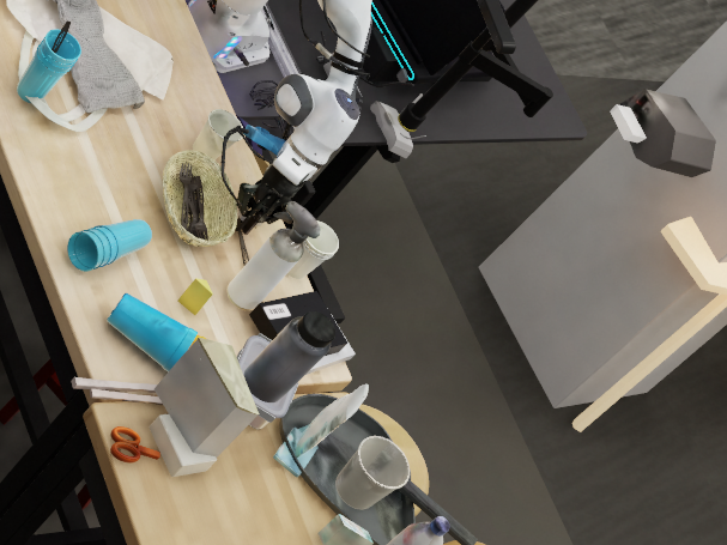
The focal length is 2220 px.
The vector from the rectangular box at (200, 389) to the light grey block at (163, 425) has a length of 0.11 metres.
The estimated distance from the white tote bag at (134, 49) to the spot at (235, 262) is 0.52 metres.
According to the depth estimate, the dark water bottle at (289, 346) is 4.00 metres from the camera.
